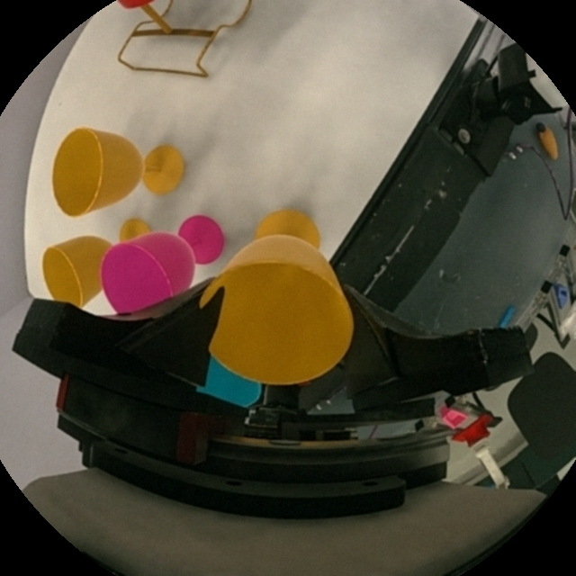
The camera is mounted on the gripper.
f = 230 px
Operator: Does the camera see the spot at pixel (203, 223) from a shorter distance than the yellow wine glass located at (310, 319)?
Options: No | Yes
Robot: No
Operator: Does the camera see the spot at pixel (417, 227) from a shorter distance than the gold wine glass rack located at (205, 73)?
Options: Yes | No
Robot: No
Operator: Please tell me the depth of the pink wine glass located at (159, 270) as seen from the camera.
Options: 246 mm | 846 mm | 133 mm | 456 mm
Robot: 246 mm
